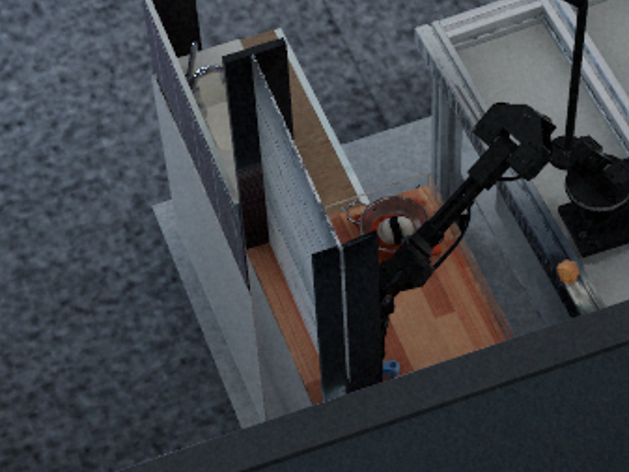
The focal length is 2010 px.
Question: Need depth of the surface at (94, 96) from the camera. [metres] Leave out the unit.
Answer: 3.86

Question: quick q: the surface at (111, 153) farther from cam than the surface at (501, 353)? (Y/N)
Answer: Y

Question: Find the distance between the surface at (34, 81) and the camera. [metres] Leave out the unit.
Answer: 3.89

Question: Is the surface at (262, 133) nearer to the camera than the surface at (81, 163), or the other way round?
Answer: surface at (262, 133)

